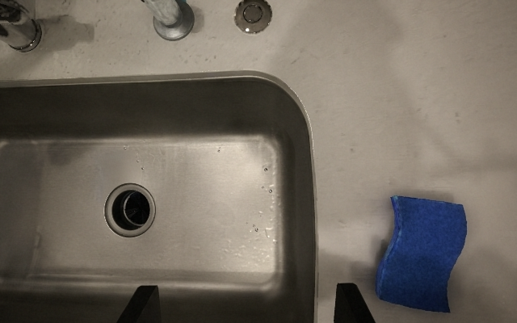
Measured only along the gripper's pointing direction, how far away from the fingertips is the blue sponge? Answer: roughly 0.141 m
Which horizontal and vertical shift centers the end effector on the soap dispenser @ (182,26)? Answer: left by 0.090 m / up by 0.169 m
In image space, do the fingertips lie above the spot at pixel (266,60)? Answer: no
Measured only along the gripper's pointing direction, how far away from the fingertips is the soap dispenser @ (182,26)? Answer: roughly 0.257 m
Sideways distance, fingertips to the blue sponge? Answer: right by 0.174 m
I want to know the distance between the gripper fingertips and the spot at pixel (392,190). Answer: roughly 0.245 m
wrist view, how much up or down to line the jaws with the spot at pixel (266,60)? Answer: up by 0.127 m
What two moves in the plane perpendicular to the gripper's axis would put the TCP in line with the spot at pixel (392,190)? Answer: right by 0.156 m / down by 0.021 m
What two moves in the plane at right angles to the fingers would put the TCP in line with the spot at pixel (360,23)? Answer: right by 0.124 m / up by 0.168 m
